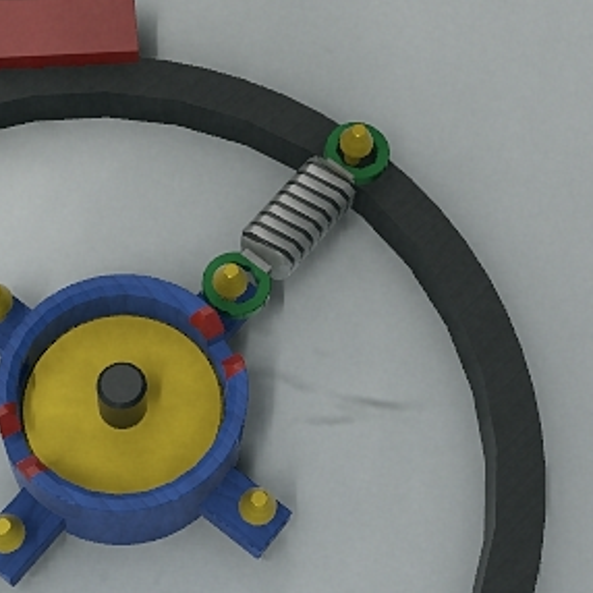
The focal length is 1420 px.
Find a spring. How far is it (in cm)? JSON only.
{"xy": [307, 187], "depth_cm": 38.0}
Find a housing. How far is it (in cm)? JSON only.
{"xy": [65, 506], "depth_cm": 33.2}
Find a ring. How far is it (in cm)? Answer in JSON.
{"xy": [71, 46], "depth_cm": 39.4}
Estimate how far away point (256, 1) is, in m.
0.43
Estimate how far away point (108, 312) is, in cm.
36.1
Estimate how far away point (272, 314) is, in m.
0.39
